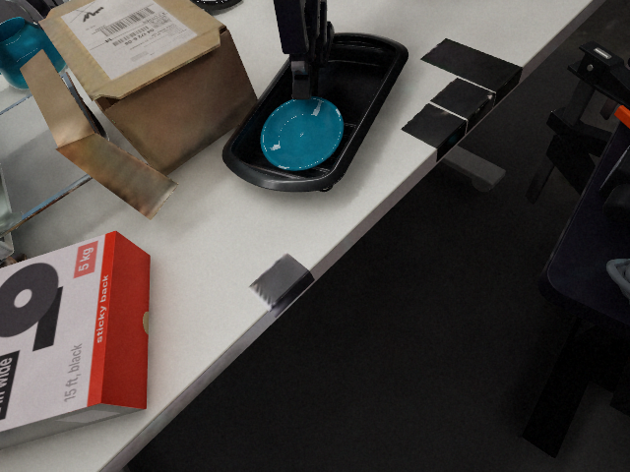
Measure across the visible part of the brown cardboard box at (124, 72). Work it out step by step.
Real size: about 27.9 cm
Opposite edges: (53, 7), (206, 147)
Size in the image = sqrt((206 - 53)^2 + (147 - 7)^2) = 207 px
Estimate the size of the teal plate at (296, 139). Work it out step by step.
Real size: about 10.0 cm
Opposite edges: (271, 164), (332, 103)
Size in the image = sqrt((332 - 271)^2 + (164 - 103)^2) = 86 px
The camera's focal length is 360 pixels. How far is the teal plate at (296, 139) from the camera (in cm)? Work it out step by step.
Distance = focal length * real size / size in the image = 360 * 10.0 / 86 = 41.9 cm
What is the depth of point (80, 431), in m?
0.321
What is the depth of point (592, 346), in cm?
83.3
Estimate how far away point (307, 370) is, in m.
1.057
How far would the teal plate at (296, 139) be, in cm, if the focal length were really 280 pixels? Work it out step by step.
Distance = focal length * real size / size in the image = 280 * 10.0 / 86 = 32.6 cm
